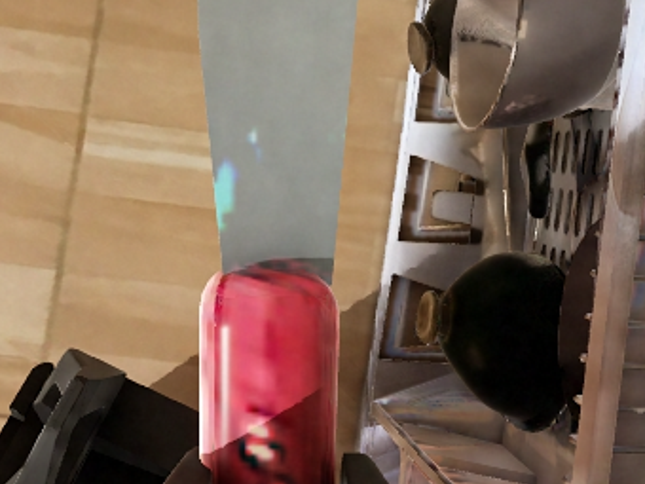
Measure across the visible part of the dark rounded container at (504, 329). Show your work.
Physical span ≈ 9.3 cm
Endpoints: (458, 375), (561, 276)
Span in the image = √((561 − 458)² + (375 − 276)²) = 143 px
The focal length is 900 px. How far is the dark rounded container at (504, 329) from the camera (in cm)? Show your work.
Distance = focal length × physical span ÷ span in the image = 900 × 9.3 ÷ 143 = 58.5 cm
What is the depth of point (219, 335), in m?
0.094
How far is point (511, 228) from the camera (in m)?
0.689
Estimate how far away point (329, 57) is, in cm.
9.5
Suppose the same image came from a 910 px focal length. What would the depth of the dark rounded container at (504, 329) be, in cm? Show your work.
Distance = focal length × physical span ÷ span in the image = 910 × 9.3 ÷ 143 = 59.2 cm
